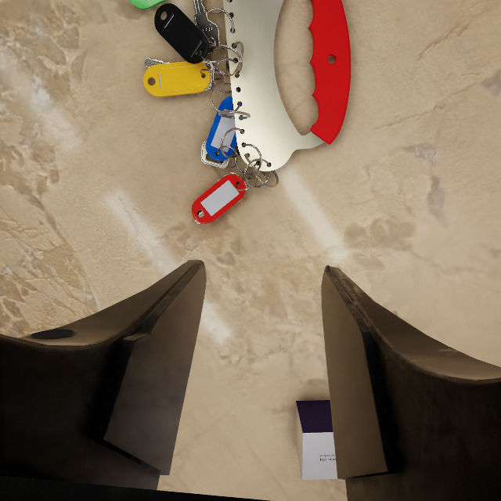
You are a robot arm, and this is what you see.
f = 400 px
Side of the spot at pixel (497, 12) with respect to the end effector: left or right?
Right.

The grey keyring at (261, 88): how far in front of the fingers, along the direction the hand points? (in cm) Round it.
Roughly 19 centimeters.

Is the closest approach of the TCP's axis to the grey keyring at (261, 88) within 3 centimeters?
No.

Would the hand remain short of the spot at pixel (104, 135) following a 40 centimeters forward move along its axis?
No.

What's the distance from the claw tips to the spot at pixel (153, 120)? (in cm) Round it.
Roughly 20 centimeters.

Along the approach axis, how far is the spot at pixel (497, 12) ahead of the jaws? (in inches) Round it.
Roughly 9 inches.

